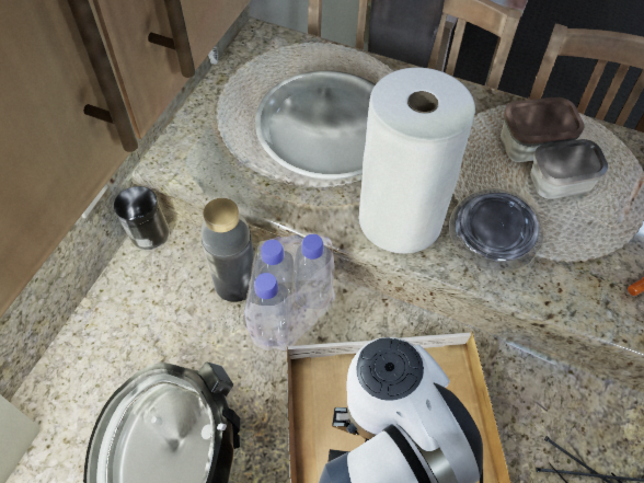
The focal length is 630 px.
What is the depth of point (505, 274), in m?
1.056
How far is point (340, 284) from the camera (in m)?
1.164
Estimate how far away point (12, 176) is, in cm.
42.5
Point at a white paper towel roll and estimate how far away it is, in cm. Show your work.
Position in the image: (395, 159)
Edges: (364, 148), (459, 172)
Span in the image = sqrt((459 - 364)**2 + (172 - 148)**2) = 98 px
Real span ~ 14.8 cm
Depth = focal length * real span / span in the image = 630 * 14.8 / 98 = 95.1 cm
